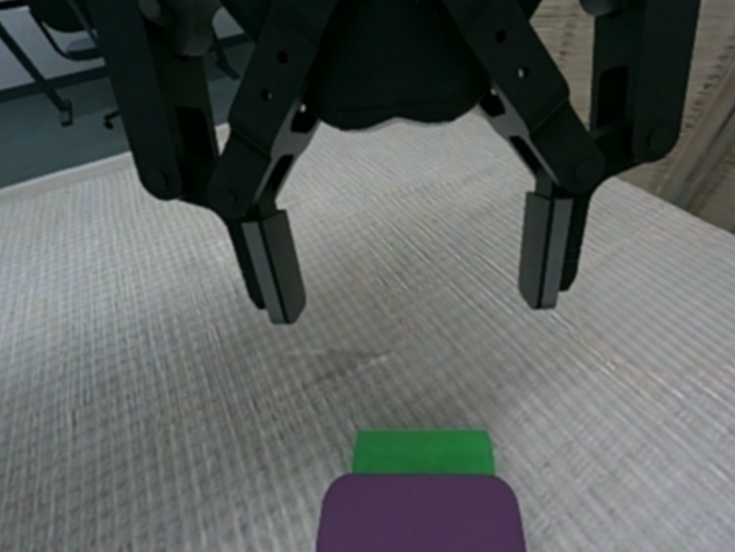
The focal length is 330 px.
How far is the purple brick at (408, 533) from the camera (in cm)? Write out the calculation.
True span ≈ 6.0 cm
Edge pixels: (317, 533), (523, 533)
Span in pixels = 523 − 317 = 206 px
Distance from the camera = focal length × true span ÷ span in pixels = 330 × 6.0 ÷ 206 = 9.6 cm
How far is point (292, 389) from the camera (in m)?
0.215
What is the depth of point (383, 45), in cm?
7.9
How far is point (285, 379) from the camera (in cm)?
21.9
